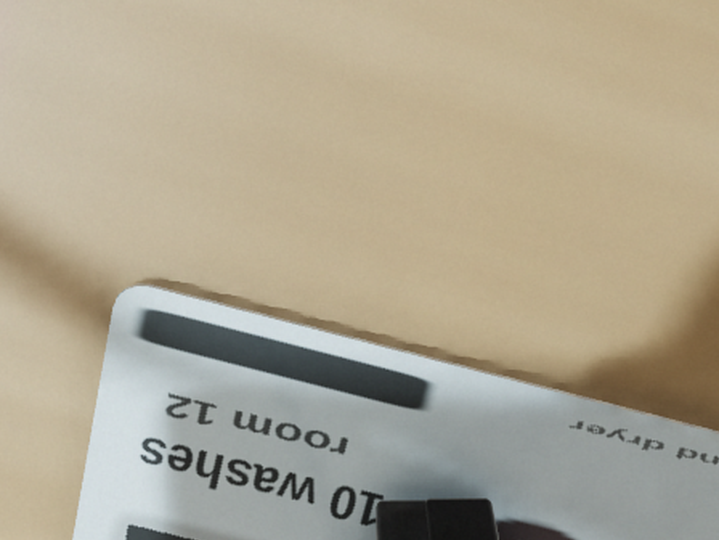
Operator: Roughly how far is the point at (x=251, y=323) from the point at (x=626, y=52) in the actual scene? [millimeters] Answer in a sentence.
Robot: My estimate is 45 millimeters.
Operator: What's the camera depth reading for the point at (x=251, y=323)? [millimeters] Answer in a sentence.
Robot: The point at (x=251, y=323) sits about 141 millimeters away.
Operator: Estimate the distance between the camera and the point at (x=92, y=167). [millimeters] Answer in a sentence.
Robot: That's 138 millimeters.
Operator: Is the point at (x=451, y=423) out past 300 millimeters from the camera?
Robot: No
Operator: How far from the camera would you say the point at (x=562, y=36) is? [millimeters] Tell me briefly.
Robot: Looks like 135 millimeters.
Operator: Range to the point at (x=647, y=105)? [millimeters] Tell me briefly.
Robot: Somewhere near 137 millimeters.
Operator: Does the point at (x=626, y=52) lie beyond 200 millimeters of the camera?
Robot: No
